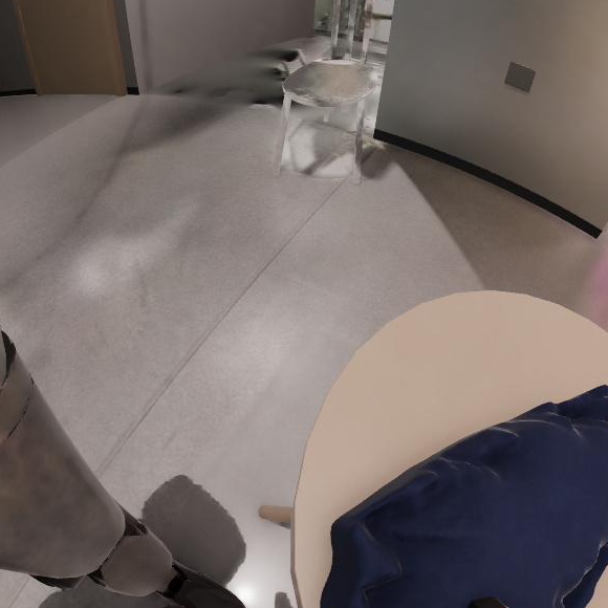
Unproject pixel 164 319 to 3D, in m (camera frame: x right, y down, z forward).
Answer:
(-0.303, 0.028, 0.825)

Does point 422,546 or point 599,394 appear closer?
point 422,546

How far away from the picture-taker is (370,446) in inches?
7.73

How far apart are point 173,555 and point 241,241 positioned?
2.447 ft

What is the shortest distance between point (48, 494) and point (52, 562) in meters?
0.048

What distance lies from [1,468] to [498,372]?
26.5cm

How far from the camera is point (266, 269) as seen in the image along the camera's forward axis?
0.941 metres

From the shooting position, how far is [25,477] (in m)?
0.101

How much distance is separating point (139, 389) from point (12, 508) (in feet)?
2.148

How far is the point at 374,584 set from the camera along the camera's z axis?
12.0 centimetres

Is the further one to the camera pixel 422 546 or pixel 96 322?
pixel 96 322

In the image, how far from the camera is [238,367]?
0.756 m

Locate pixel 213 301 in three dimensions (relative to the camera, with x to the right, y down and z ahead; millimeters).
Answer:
(-201, -8, 866)

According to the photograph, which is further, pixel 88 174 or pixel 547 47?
pixel 88 174

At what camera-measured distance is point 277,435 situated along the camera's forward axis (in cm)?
66.7

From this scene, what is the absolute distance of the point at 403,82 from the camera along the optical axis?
4.215 feet

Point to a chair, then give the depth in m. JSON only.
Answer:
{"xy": [341, 77], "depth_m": 1.125}

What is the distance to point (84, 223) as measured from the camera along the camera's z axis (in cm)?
105.4
